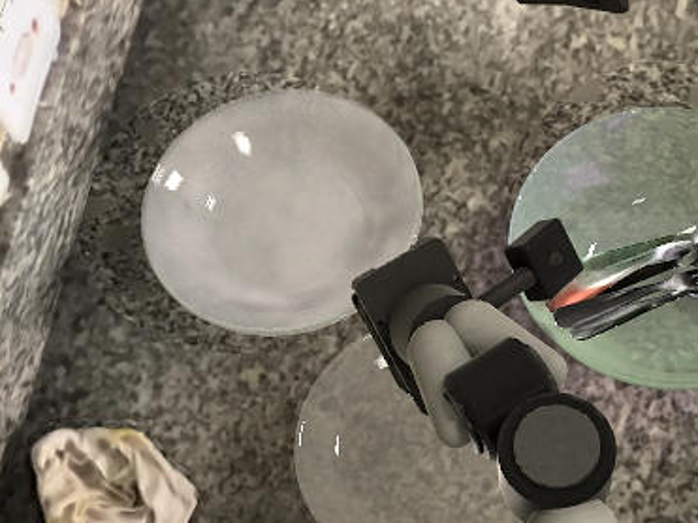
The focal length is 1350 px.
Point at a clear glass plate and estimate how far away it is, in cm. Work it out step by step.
Position in the image: (281, 236)
Opposite edges: (183, 304), (375, 113)
Size in the image = √((375 − 183)² + (304 − 113)²) = 271 px
Actual size ≈ 22.2 cm
Distance = focal length × actual size ÷ size in the image = 1350 × 22.2 ÷ 271 = 110.6 cm
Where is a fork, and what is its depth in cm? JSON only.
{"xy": [602, 303], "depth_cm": 102.1}
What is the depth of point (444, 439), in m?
0.774
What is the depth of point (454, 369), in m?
0.786
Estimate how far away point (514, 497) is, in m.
0.727
